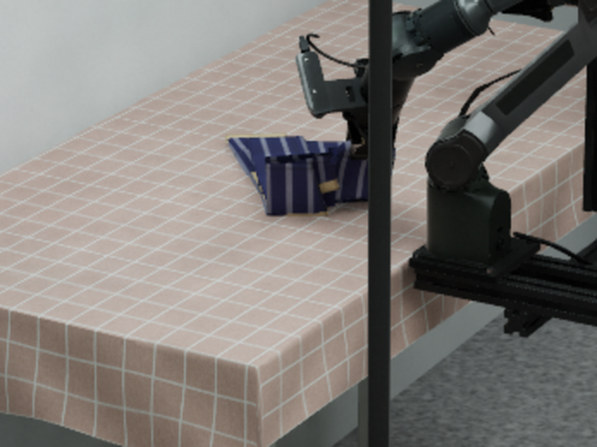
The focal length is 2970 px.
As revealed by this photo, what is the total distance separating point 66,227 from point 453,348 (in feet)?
5.354

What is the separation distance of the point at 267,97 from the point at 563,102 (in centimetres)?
40.3

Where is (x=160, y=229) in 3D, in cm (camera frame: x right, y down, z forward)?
(-16.6, 0.7, 359.1)

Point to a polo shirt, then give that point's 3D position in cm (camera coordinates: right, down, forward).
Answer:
[298, 165], at (0.0, -6.9, 357.4)

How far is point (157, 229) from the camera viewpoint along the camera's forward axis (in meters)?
3.591

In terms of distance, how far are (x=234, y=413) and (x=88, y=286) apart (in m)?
0.286

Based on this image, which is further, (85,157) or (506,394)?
(506,394)

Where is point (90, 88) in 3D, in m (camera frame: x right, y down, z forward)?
(-0.276, -0.179, 3.932)

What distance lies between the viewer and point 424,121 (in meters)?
3.957

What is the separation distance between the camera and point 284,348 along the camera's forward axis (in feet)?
10.676

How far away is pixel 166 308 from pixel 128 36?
730 mm

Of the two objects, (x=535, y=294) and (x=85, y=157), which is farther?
(x=85, y=157)

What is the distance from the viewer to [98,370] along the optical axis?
3.313m

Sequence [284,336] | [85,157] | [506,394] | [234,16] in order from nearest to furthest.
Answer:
[284,336], [85,157], [234,16], [506,394]

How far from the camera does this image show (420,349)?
16.409 ft

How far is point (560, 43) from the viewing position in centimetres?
332.5

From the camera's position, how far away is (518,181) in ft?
12.269

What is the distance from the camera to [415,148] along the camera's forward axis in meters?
3.855
